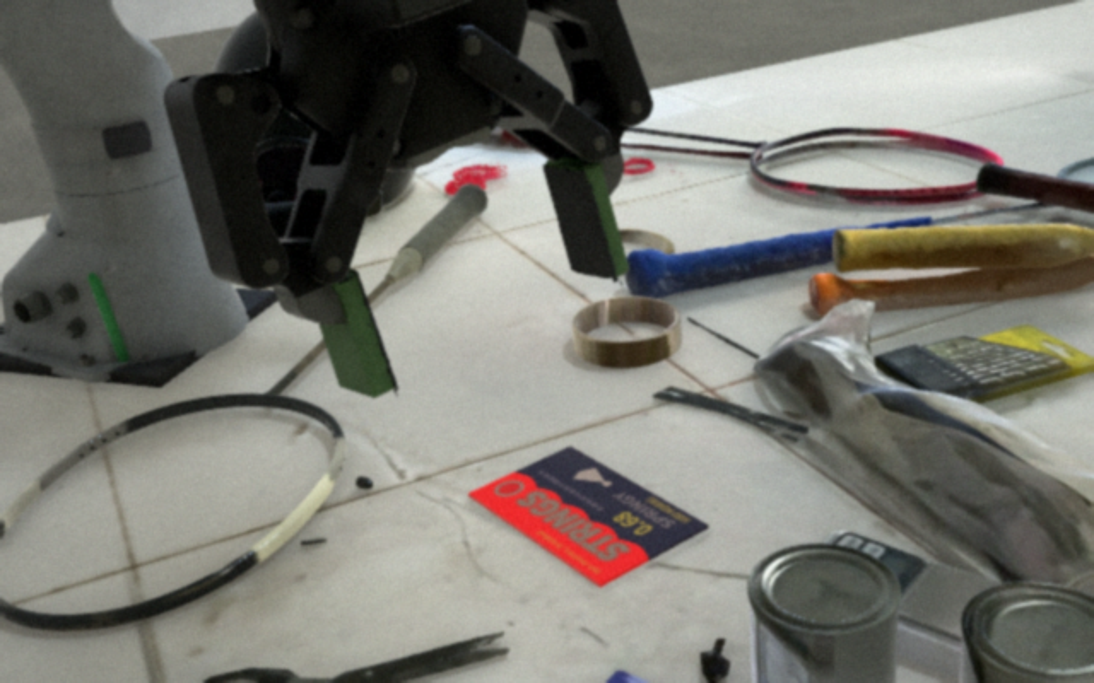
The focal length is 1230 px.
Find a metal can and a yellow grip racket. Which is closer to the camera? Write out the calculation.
Metal can: pixel (838, 651), depth ≈ 51.6 cm
Yellow grip racket: pixel (1009, 248), depth ≈ 93.3 cm
Compare the depths: 51.6 < 93.3
Closer to the camera: metal can
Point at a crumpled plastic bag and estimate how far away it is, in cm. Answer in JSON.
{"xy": [857, 414], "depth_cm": 75.3}
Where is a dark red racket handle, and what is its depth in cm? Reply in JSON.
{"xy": [1033, 188], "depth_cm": 108.8}
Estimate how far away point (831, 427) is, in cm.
76.7
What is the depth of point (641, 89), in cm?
40.2
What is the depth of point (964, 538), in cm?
65.2
